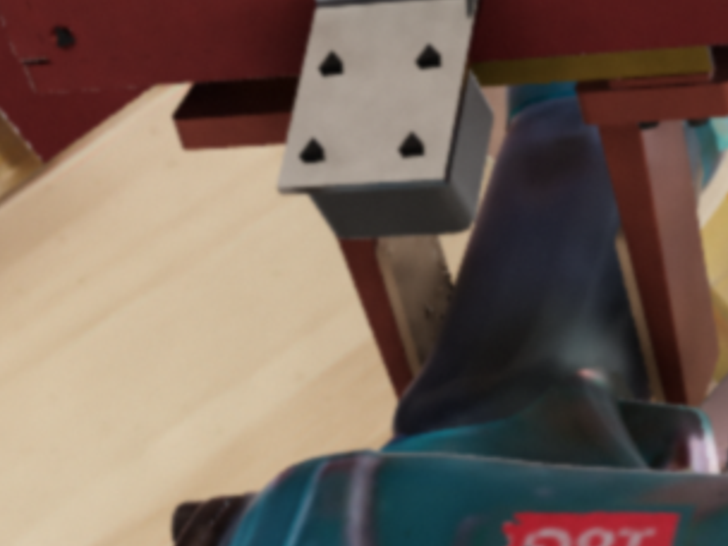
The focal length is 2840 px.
Estimate how far from the lens point 602,185 is. Measure in cm. Tell me briefly.
Answer:
Around 50.0 cm.
So how far away from us is point 439,312 in this picture, in cm? Answer in a sentence.
Answer:
It's about 50.4 cm away.
Say the depth of point 444,343. Measure in cm. Answer in a sentence.
Answer:
Its depth is about 48.1 cm.
Need to know how much deeper point 338,372 is than point 551,192. Measure in cm. Answer in a sentence.
Answer:
Depth difference is 18.6 cm.
